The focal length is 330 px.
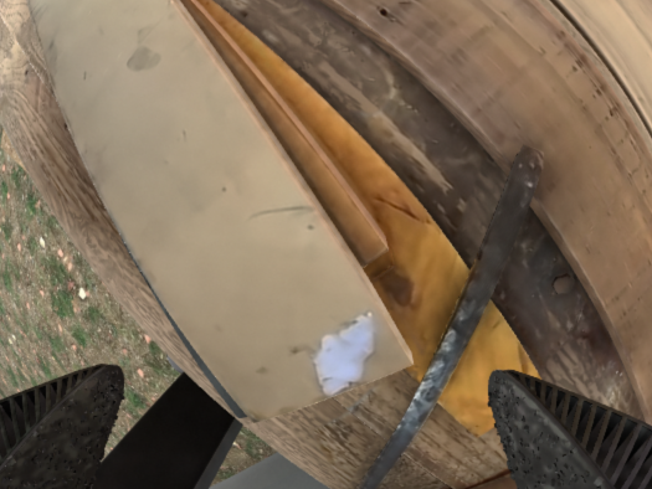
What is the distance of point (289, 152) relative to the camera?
0.392 feet

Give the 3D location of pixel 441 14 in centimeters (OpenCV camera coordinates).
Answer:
(5.4, -11.0, 12.5)

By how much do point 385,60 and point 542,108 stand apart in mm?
81

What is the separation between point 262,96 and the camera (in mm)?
117

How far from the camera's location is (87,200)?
7.72 inches

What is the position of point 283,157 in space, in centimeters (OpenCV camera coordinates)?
(-1.4, -3.0, 11.0)

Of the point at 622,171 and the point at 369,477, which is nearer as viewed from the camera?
the point at 622,171

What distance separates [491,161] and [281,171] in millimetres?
110

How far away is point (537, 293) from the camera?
162 mm

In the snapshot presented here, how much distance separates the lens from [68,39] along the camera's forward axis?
110mm

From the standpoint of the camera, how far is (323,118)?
0.146 meters

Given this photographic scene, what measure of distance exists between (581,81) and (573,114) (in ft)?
0.066

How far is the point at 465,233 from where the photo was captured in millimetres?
163

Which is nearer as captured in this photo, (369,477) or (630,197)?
(630,197)

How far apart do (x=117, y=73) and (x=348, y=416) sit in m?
0.232

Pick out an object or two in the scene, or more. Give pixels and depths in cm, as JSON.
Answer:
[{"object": "cream wooden board", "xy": [134, 124], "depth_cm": 11.4}, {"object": "dark steel file", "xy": [481, 274], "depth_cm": 13.8}, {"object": "light orange wooden plank", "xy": [332, 188], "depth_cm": 12.0}]

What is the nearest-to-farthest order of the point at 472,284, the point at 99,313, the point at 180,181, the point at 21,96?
the point at 180,181, the point at 472,284, the point at 21,96, the point at 99,313

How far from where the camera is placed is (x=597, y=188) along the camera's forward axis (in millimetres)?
129
